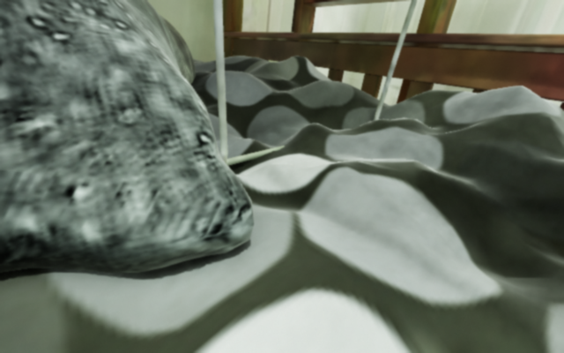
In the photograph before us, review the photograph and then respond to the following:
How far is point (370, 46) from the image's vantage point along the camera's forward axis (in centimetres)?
51.3

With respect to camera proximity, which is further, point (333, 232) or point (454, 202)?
point (454, 202)

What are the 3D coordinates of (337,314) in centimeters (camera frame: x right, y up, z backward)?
(1.5, -3.8, -7.4)

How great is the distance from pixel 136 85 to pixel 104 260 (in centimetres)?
5.6

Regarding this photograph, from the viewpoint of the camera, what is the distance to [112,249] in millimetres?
76

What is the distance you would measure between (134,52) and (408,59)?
47.6 centimetres

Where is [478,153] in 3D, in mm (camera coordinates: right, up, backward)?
(148, 17, -202)

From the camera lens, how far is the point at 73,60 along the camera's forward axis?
0.088 meters

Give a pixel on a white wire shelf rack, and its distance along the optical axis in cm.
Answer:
(220, 45), 17.6 cm

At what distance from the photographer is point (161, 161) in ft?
0.268

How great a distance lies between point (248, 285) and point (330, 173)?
0.294ft

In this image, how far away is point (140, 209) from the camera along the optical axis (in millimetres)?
75

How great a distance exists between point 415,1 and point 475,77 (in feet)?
0.612

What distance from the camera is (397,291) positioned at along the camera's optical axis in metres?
0.084

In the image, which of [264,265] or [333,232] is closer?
[264,265]

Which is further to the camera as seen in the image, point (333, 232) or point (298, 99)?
point (298, 99)

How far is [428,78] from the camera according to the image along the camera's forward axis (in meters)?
0.439

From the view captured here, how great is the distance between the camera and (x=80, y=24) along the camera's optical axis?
96mm
